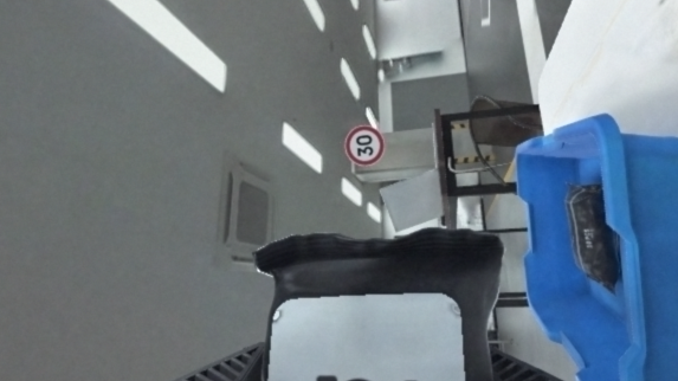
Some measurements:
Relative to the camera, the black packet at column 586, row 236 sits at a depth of 388 millimetres.
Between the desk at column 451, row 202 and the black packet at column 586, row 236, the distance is 1052 millimetres.
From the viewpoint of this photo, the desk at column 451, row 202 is 1425 millimetres away.
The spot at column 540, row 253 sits 507 millimetres from the camera.
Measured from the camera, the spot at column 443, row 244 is 113 millimetres away.
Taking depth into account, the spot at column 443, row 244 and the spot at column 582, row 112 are 456 millimetres apart.
